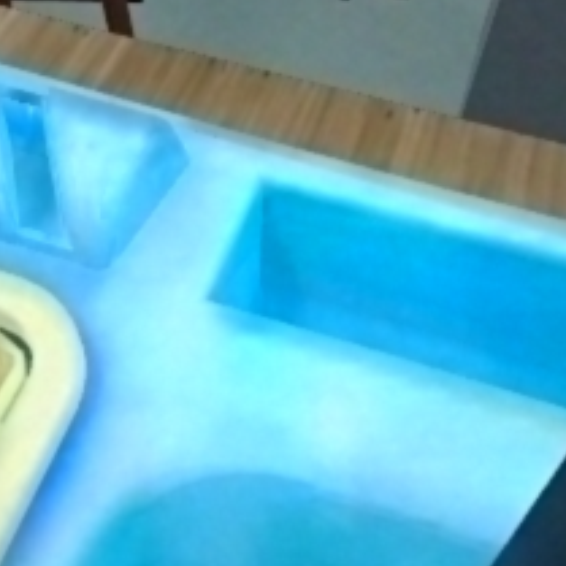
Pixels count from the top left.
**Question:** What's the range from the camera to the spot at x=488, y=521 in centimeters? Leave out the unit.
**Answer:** 13.1

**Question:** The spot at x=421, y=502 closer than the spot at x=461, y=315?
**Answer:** yes

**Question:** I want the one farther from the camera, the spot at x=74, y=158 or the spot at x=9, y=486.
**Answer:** spot at x=74, y=158

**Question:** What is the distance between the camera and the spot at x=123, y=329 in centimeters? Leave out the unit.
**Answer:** 14.6

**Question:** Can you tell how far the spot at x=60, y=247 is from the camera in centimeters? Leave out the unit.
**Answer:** 15.2

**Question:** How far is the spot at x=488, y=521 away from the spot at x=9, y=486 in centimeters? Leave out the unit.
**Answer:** 7.2

